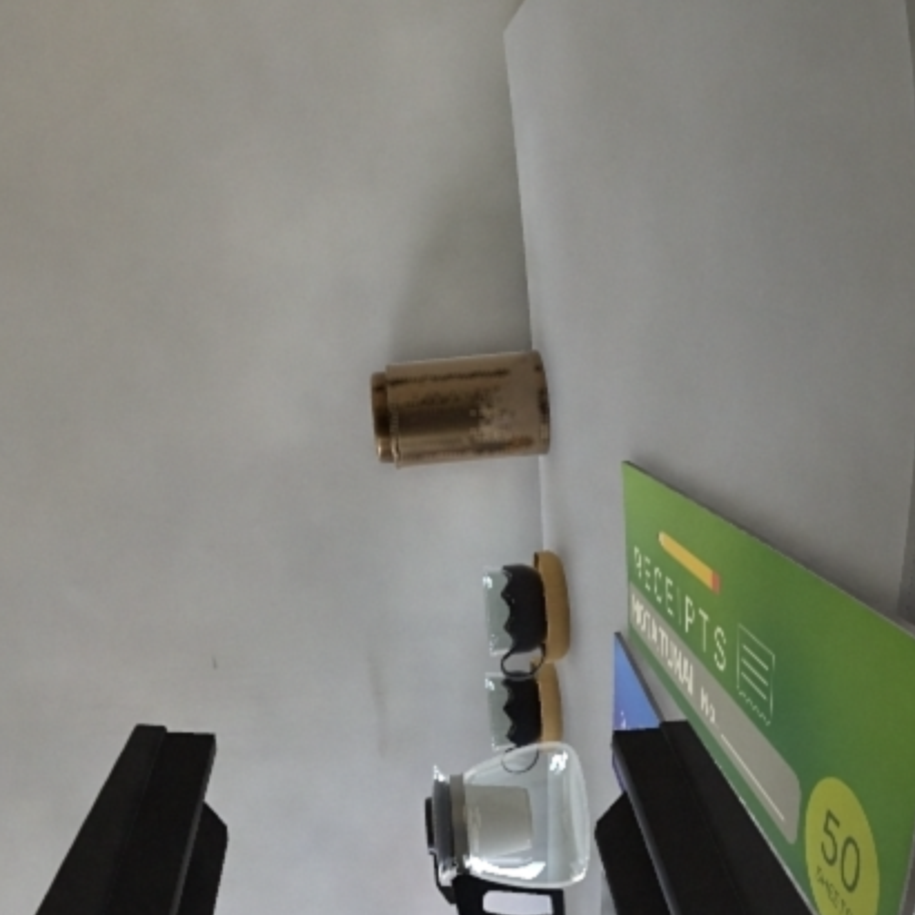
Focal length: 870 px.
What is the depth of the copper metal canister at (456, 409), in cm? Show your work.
Actual size ≈ 12.7 cm
Edge pixels: (389, 416), (549, 401)
Size in the image = sqrt((549 - 389)^2 + (416 - 401)^2) = 161 px
Depth = focal length * actual size / size in the image = 870 * 12.7 / 161 = 68.6 cm
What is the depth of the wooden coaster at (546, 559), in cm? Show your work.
Actual size ≈ 9.0 cm
Edge pixels: (547, 550), (560, 660)
Size in the image = sqrt((560 - 547)^2 + (660 - 550)^2) = 111 px
Depth = focal length * actual size / size in the image = 870 * 9.0 / 111 = 70.5 cm
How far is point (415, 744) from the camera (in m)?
0.886
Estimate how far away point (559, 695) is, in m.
0.748
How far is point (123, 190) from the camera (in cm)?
72.1
